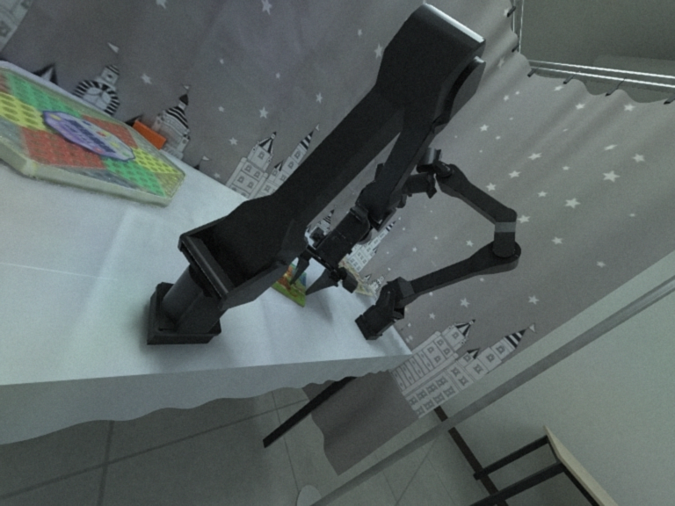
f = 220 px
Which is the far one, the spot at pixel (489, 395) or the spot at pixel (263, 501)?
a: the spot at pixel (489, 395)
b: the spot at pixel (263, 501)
b
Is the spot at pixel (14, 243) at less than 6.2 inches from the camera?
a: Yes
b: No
b
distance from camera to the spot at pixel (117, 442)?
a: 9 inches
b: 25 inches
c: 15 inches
b
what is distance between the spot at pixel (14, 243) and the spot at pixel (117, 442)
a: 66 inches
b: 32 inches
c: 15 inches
b
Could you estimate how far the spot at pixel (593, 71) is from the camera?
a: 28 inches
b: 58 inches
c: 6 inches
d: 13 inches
a
